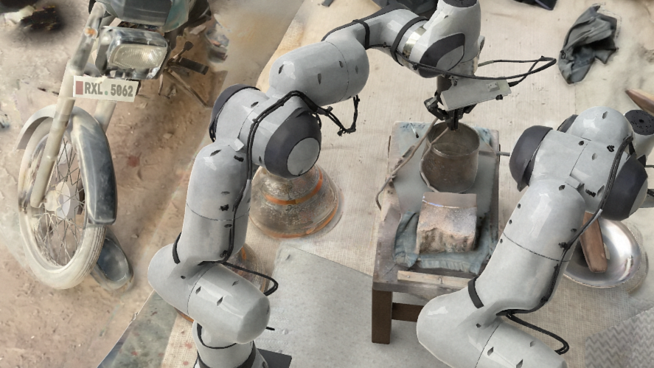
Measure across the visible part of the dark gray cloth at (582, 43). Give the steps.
True size ≈ 16.1 cm
Endpoints: (567, 31), (606, 62)
Size in the image = √((606 - 567)² + (62 - 31)²) = 50 px
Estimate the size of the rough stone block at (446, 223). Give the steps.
True size ≈ 12.7 cm
Endpoints: (445, 251), (448, 192)
Size in the image = √((448 - 445)² + (251 - 192)²) = 59 px
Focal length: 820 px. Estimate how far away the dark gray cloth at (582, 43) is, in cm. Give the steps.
Depth = focal length · true size / size in the image = 820 · 16.1 / 50 = 264.0 cm
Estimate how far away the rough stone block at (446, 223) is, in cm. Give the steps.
Depth = focal length · true size / size in the image = 820 · 12.7 / 59 = 176.5 cm
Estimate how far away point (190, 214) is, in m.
1.364
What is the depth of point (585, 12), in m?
2.607
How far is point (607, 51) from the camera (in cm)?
250.4
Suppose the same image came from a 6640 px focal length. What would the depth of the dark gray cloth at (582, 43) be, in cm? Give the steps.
Depth = focal length · true size / size in the image = 6640 · 16.1 / 50 = 2138.1 cm
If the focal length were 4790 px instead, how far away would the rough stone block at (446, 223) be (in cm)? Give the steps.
Depth = focal length · true size / size in the image = 4790 · 12.7 / 59 = 1031.1 cm
